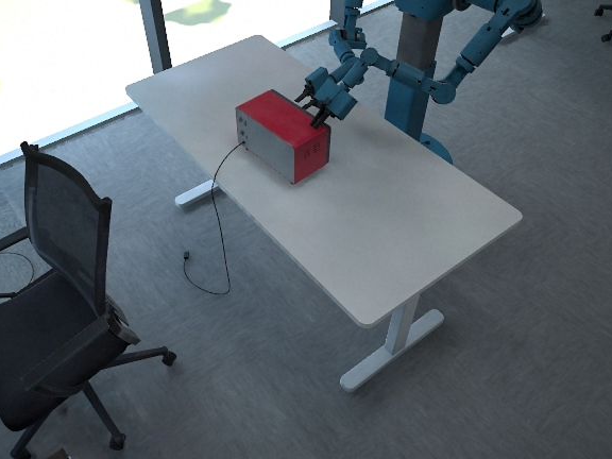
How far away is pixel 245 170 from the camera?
2.200 metres

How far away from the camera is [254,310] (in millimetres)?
2632

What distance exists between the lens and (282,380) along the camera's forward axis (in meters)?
2.402

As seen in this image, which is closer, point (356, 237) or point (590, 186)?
point (356, 237)

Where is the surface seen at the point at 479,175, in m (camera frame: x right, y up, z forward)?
(0.969, 0.301, 3.281)

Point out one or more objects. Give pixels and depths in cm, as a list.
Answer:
- toaster oven [266, 131]: 206.7 cm

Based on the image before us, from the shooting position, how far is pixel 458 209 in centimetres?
208.4

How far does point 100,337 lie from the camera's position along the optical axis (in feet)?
6.396

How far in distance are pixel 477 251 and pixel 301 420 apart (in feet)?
3.164

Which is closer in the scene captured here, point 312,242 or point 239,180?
point 312,242

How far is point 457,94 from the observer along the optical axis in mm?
3806

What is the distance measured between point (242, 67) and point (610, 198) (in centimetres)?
207.4

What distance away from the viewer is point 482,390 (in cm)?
240.6

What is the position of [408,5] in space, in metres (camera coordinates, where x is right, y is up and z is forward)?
(0.396, 0.867, 2.252)

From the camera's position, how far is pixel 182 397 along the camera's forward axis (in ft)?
7.661

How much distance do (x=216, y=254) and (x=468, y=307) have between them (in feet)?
4.016

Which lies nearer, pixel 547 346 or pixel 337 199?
pixel 337 199

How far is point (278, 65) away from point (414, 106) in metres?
0.661
